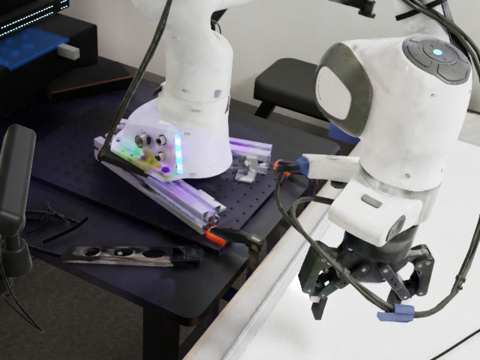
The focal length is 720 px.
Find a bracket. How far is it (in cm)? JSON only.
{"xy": [190, 255], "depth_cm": 116.8}
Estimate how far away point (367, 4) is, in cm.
151.8
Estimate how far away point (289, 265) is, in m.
1.14
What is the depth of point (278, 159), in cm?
144.5
